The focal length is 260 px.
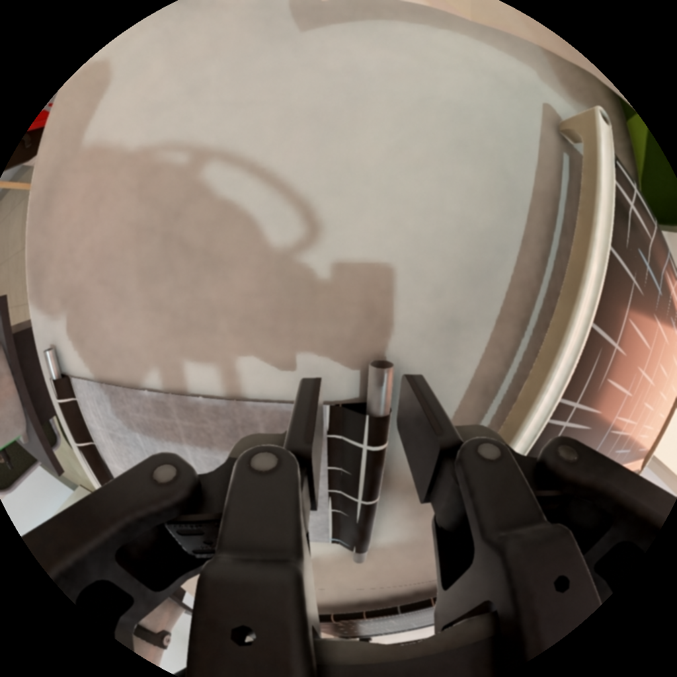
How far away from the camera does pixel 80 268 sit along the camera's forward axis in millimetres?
102

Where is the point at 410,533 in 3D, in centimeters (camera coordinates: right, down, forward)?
(5.7, 15.5, 15.9)

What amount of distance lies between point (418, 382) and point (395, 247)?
59 millimetres

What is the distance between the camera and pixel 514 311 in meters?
0.110

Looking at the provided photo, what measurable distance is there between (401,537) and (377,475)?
10.1cm

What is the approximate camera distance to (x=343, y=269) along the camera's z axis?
0.106 m

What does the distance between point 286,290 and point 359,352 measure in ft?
0.139

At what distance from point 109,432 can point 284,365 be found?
0.162m

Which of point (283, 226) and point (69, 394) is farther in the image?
point (69, 394)

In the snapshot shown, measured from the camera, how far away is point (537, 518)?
23 millimetres

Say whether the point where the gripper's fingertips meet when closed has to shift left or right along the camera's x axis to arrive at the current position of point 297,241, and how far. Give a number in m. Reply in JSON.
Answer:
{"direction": "left", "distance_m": 0.025}

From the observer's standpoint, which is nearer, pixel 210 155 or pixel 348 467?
pixel 210 155

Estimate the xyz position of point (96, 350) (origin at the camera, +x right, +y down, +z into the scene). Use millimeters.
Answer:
(-159, 8, 117)

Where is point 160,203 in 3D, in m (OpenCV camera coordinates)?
(-0.089, -0.067, 0.095)

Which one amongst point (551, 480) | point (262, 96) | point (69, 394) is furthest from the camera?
point (69, 394)

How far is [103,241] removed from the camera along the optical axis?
0.099 meters

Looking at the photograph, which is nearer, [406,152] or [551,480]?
[551,480]

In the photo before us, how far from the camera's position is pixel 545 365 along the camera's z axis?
0.284 feet

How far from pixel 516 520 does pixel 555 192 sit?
0.158m

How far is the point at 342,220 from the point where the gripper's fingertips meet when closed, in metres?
0.072

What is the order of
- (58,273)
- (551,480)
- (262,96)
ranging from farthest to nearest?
1. (58,273)
2. (262,96)
3. (551,480)

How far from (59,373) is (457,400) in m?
0.289

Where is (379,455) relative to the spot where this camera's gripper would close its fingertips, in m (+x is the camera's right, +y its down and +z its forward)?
(0.012, 0.037, 0.031)

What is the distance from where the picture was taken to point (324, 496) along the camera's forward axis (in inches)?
5.51

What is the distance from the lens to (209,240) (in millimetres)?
102

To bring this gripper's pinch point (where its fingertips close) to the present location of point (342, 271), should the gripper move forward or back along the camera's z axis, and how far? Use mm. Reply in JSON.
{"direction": "forward", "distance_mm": 19}

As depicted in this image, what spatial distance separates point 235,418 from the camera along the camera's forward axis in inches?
4.88
